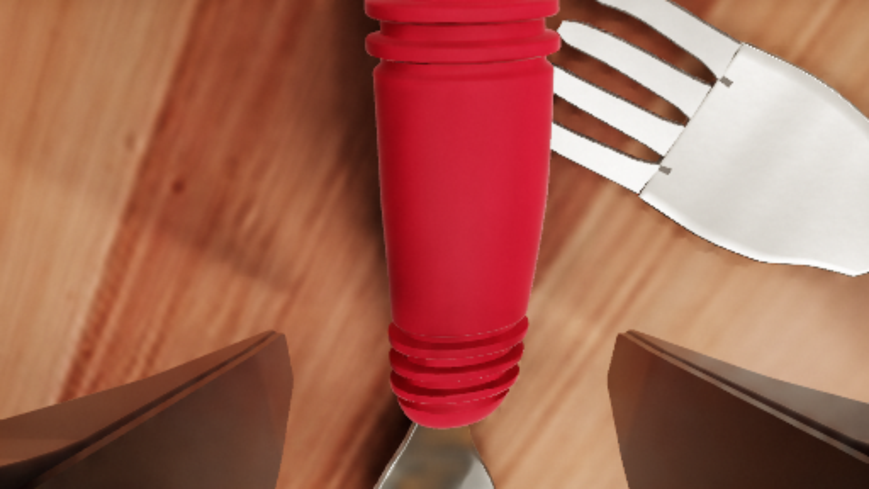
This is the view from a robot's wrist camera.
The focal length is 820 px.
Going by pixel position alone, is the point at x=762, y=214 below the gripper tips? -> no
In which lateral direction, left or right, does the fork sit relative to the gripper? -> right
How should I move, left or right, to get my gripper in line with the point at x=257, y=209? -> left
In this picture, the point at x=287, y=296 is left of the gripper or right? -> left
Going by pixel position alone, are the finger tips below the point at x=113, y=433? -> no
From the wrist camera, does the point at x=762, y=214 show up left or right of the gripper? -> right
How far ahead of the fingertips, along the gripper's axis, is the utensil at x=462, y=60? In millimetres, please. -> approximately 7 mm
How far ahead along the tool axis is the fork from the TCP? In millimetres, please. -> approximately 14 mm
